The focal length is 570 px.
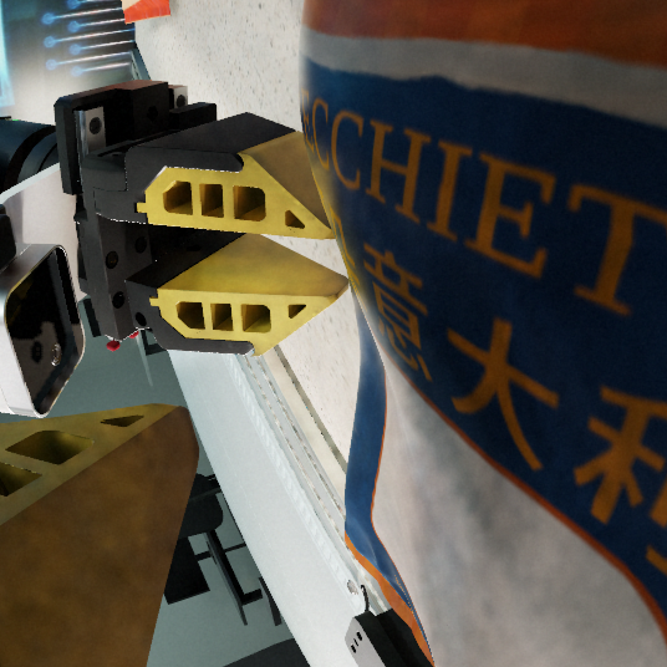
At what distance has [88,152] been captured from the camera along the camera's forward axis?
18.0 cm

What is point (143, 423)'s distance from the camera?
89mm

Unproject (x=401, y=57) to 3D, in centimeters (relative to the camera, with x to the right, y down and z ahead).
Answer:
(0.7, -3.1, 5.9)

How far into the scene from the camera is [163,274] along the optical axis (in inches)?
7.83

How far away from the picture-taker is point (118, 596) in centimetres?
7.8

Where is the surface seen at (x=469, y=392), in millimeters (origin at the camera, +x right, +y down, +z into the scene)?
(15, 7, 64)

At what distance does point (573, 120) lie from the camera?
0.139ft

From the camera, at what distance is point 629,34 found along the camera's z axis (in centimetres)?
3.7

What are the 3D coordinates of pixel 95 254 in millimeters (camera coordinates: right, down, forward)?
(-85, -25, 190)

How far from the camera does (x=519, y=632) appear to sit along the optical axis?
73mm

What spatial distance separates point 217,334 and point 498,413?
14.9 cm

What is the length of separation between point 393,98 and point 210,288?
0.14 metres

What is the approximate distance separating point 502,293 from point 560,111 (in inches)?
0.73

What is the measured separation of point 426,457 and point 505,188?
52 mm

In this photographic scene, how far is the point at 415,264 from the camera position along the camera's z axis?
0.06 m

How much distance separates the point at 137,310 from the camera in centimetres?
20.1
